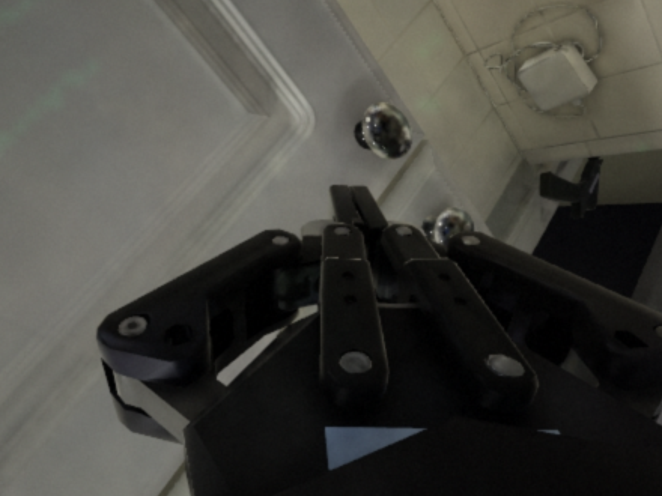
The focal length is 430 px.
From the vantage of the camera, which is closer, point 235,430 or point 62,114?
point 235,430

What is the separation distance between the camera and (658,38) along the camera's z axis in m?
0.581

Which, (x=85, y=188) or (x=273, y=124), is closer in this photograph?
(x=85, y=188)

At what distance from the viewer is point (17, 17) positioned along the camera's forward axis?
0.473 ft

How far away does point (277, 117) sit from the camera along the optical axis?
0.213 m

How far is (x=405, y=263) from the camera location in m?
0.110

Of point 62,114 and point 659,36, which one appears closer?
point 62,114

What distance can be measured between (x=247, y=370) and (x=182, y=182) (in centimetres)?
12.1

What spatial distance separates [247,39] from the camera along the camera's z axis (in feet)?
0.654

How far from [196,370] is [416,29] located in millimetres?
721

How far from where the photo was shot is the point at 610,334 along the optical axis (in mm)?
94

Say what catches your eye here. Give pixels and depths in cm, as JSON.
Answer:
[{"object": "white power adapter", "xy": [549, 81], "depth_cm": 66.9}]

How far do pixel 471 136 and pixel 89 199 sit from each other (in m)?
0.717

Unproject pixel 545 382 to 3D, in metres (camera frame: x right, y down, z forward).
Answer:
(0.040, 0.025, 0.085)

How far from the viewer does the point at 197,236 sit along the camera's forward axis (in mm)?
191

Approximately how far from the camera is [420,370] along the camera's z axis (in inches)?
3.31

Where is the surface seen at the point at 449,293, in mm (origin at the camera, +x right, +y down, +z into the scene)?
(25, 10, 96)

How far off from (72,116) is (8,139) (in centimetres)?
2.4
